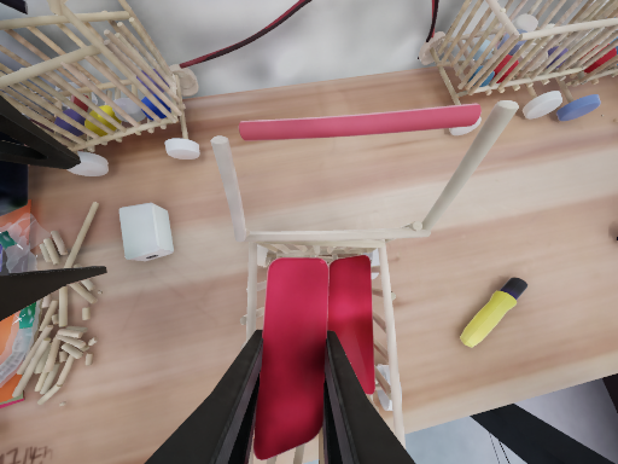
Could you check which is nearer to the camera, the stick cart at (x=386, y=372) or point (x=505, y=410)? The stick cart at (x=386, y=372).
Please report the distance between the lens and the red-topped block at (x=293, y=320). 84mm.
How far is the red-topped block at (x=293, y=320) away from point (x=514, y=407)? 462mm.
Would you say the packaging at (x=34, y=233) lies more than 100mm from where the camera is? Yes.
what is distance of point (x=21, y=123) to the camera 108mm.
